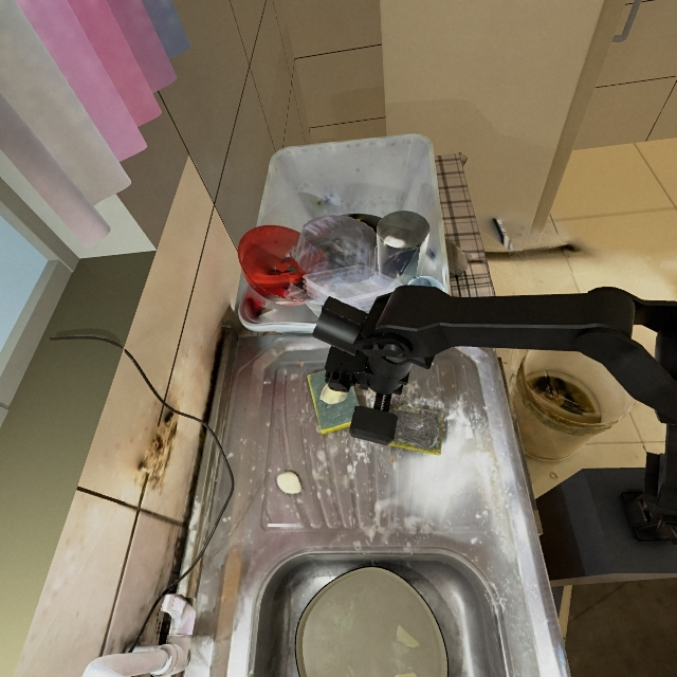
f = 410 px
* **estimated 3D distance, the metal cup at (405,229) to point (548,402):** 88.0 centimetres
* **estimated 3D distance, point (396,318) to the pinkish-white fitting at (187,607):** 42.6 centimetres
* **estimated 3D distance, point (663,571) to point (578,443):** 71.7 centimetres
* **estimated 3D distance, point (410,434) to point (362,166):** 69.4 centimetres
